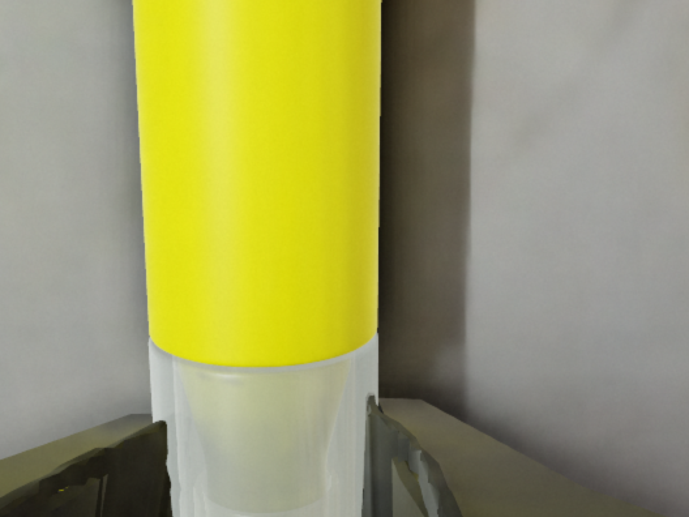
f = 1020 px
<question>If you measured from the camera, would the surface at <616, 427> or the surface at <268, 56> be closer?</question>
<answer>the surface at <268, 56></answer>
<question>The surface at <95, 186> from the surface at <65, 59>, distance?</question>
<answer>0.9 centimeters</answer>
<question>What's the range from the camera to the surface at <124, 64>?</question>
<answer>7.1 centimeters</answer>
